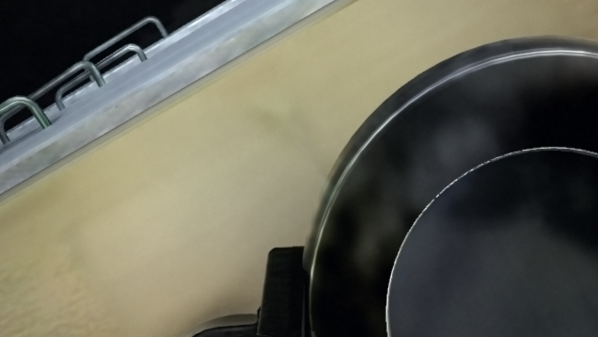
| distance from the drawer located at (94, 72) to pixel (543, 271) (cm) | 57.6 |
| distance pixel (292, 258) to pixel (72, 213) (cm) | 14.7 |
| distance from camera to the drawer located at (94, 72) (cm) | 67.2 |
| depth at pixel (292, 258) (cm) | 14.9 |
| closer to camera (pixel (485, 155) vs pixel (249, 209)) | pixel (485, 155) |
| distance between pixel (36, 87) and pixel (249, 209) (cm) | 95.1 |
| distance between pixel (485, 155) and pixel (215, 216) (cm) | 15.2 |
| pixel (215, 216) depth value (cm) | 27.3 |
